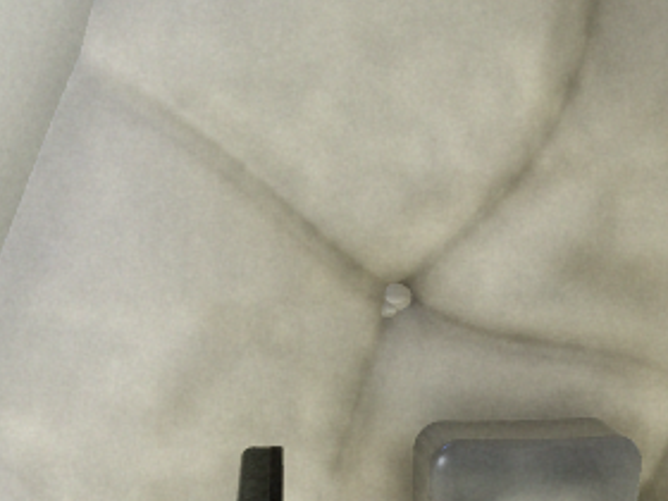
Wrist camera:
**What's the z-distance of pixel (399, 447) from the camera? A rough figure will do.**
Approximately 19 centimeters.

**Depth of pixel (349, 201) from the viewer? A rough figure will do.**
Approximately 17 centimeters.

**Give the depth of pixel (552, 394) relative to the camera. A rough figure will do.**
Approximately 19 centimeters.

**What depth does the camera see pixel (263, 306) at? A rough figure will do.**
Approximately 17 centimeters.

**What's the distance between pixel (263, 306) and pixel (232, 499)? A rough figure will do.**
Approximately 4 centimeters.

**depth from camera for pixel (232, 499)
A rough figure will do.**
Approximately 18 centimeters.

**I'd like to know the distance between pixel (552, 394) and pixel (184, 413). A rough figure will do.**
Approximately 7 centimeters.

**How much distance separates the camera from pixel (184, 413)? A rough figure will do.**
Approximately 17 centimeters.

